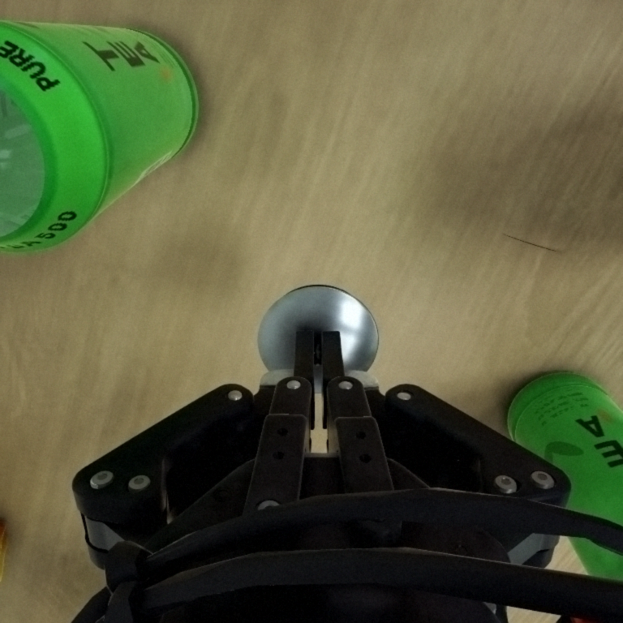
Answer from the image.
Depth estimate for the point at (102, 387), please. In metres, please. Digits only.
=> 0.372
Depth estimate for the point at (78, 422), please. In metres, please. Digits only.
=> 0.384
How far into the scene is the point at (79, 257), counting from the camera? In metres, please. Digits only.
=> 0.333
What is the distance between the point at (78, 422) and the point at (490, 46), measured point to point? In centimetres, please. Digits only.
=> 35.2
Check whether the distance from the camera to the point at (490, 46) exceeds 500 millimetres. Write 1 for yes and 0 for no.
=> 0
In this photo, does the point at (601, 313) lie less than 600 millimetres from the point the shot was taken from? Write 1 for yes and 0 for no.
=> 1
